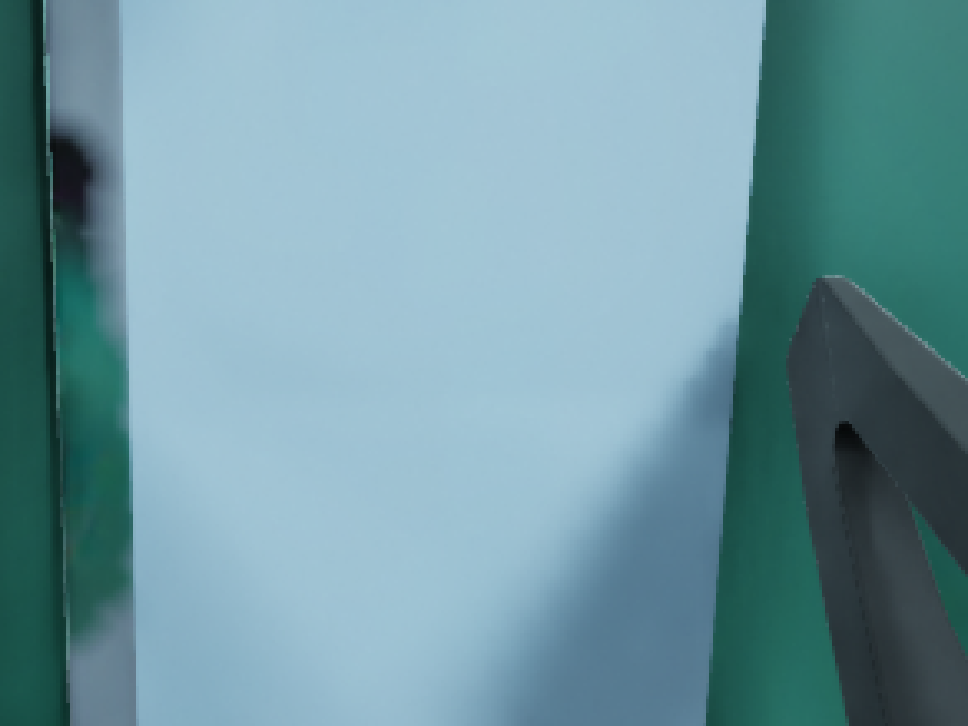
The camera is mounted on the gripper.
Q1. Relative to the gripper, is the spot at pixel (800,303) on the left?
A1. No.

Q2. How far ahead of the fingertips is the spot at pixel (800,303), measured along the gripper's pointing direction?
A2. 10 mm.

